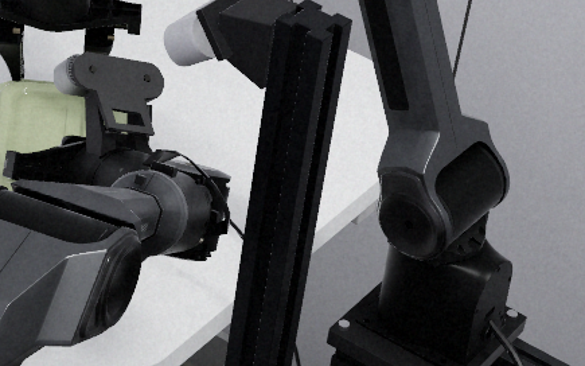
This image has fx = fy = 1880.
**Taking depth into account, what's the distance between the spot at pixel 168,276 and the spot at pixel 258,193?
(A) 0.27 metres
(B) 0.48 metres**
(B)

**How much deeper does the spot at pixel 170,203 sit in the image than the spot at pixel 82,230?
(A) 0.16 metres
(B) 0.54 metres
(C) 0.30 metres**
(A)

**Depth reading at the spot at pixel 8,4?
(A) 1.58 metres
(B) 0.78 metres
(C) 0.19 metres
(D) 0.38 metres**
(A)

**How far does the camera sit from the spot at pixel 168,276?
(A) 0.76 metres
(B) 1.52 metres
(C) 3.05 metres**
(B)

